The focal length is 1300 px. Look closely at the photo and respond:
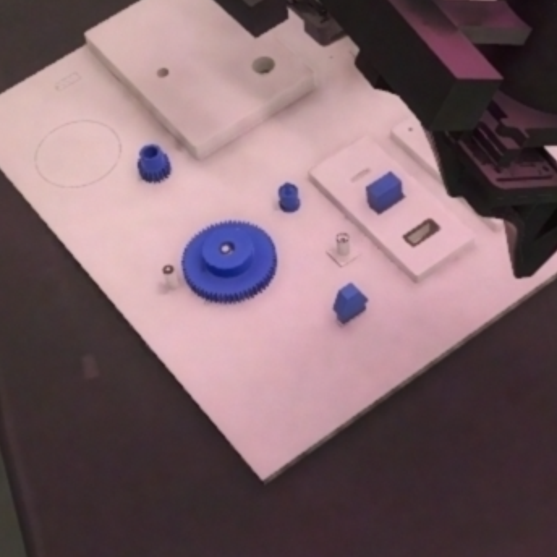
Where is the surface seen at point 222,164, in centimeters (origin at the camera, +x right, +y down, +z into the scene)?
(-3.9, -7.9, 91.5)

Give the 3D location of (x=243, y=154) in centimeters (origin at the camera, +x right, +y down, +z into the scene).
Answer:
(-2.4, -8.6, 91.9)

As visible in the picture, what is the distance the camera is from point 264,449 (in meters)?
0.78

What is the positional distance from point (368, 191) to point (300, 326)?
0.10 m

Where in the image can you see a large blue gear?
(242, 267)

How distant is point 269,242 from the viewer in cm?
86.0

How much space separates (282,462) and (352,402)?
0.06m

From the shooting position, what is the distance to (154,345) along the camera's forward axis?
0.83m

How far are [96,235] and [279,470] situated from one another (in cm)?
22.3

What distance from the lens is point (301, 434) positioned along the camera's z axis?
78.4 cm

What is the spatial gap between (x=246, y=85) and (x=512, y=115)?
0.40 meters

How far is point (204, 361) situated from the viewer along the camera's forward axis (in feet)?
2.70

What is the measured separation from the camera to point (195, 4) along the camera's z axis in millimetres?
992

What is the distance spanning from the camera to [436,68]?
50.0 centimetres

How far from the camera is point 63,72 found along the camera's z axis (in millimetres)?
984
